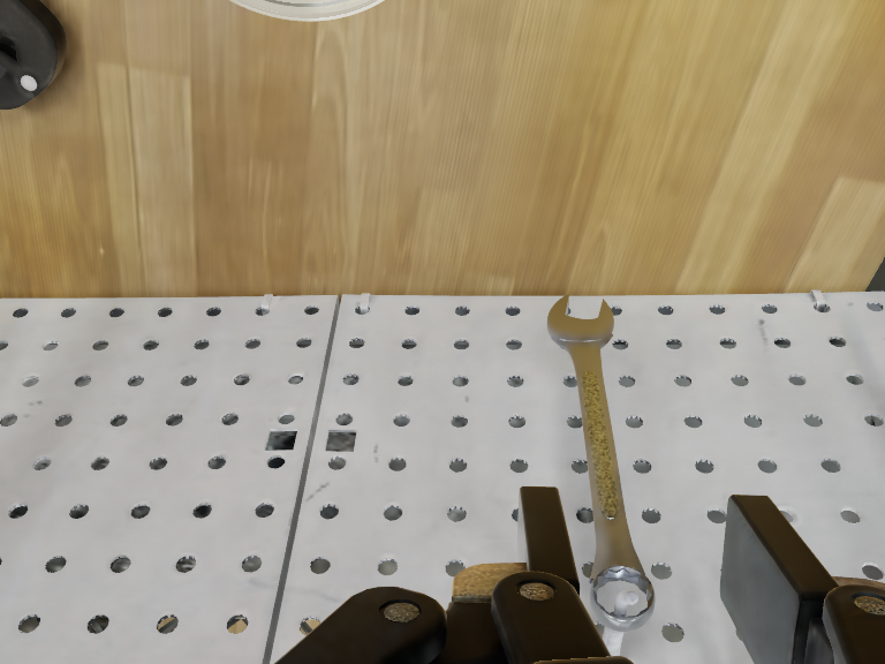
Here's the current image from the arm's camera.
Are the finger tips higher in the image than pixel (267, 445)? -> no
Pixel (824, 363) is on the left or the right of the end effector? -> right
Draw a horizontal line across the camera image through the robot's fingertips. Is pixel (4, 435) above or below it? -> above
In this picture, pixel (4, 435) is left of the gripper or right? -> left
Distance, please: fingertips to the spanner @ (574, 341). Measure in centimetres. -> 20.5 cm
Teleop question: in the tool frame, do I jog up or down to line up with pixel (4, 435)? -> down
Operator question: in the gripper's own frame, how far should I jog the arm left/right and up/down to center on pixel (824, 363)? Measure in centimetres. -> right 12.8 cm / down 3.2 cm
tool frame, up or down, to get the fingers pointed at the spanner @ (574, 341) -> down
